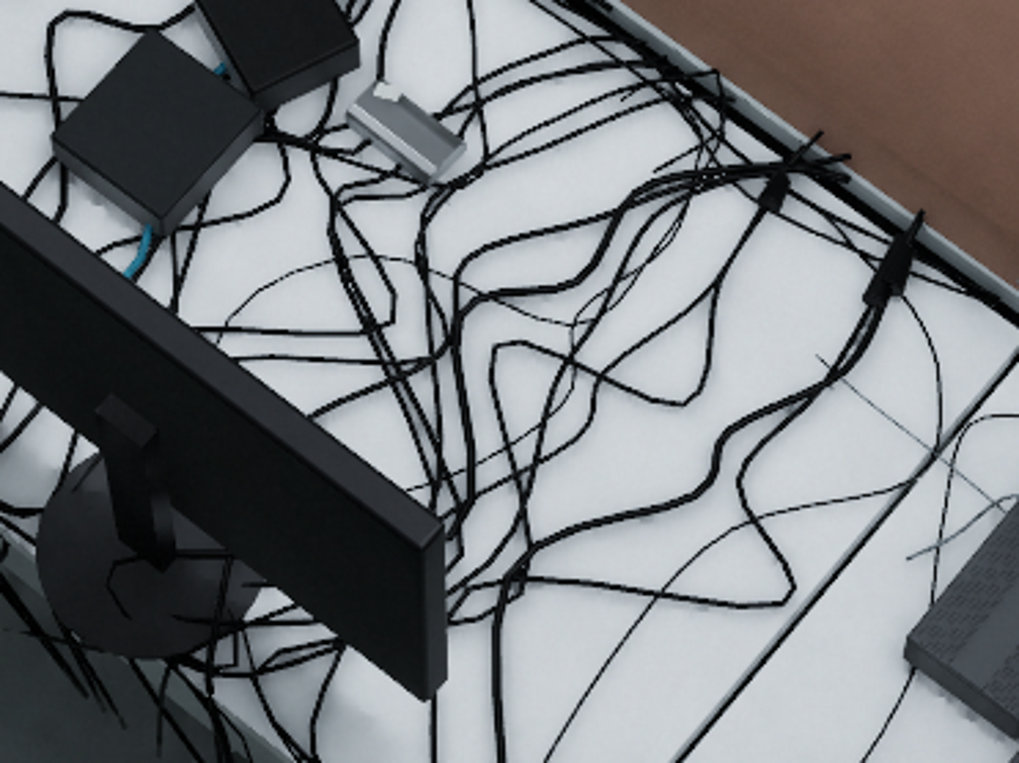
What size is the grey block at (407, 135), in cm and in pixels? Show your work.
Physical size ≈ 10.4 cm
Endpoints: (359, 96), (450, 170)
Size in the image = sqrt((450 - 359)^2 + (170 - 96)^2) = 117 px
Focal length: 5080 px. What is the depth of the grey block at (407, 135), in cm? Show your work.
Depth = focal length * physical size / size in the image = 5080 * 10.4 / 117 = 451.6 cm
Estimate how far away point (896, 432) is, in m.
4.365
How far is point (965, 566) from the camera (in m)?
4.251
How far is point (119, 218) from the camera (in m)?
4.473
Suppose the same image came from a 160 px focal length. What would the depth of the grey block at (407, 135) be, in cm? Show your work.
Depth = focal length * physical size / size in the image = 160 * 10.4 / 117 = 14.2 cm
